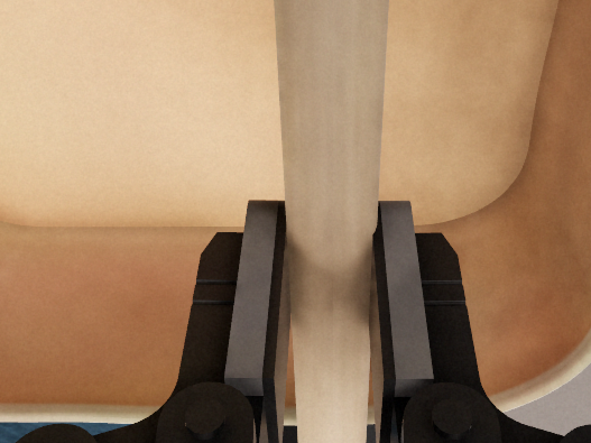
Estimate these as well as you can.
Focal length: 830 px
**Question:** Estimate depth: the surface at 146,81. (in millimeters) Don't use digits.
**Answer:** One hundred eighty-six millimetres

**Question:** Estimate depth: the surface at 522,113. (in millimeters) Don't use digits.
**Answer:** One hundred eighty-seven millimetres

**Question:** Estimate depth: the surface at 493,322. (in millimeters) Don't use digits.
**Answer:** One hundred eighty-nine millimetres

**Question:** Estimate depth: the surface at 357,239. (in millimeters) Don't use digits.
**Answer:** One hundred twenty-seven millimetres

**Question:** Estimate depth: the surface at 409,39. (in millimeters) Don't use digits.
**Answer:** One hundred seventy-five millimetres

